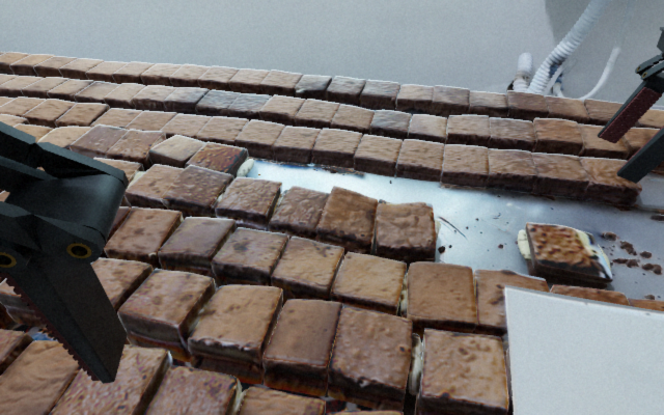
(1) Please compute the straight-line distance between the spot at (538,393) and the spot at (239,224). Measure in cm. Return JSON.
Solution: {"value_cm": 31.0}
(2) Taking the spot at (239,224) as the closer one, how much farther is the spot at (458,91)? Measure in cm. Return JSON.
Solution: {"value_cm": 21.4}
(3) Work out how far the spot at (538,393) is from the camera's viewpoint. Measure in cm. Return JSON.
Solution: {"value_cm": 26.7}
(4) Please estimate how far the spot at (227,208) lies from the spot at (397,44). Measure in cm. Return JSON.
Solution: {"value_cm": 105.0}
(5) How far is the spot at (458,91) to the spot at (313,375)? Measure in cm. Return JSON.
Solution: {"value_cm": 52.0}
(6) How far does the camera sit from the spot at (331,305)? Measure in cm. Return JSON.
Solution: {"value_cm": 32.6}
